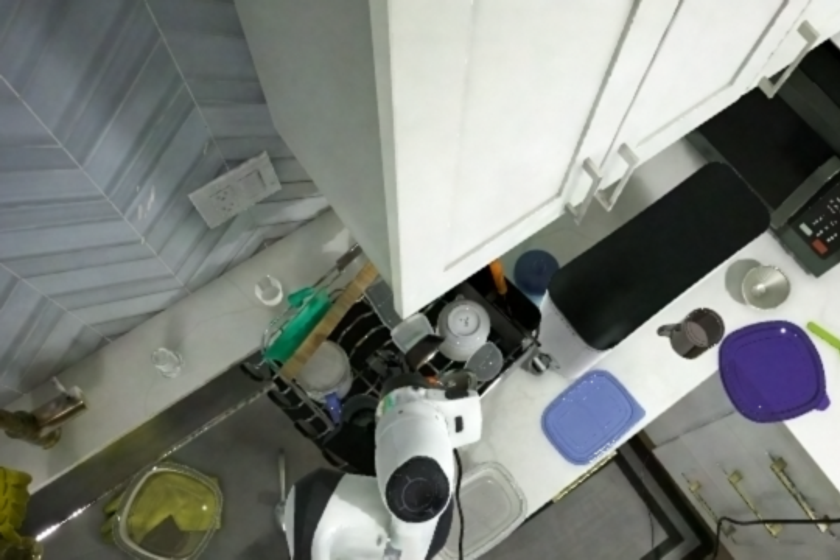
Question: Estimate the camera's range to the drawer seen at (671, 451).
Answer: Approximately 208 centimetres.

Question: Any idea how wide the purple lid seen at (770, 385) is?
Answer: Approximately 19 centimetres.

Question: Is the large rectangular container seen at (640, 257) more than 8 centimetres wide, edge to edge? (yes/no)
Answer: Yes.

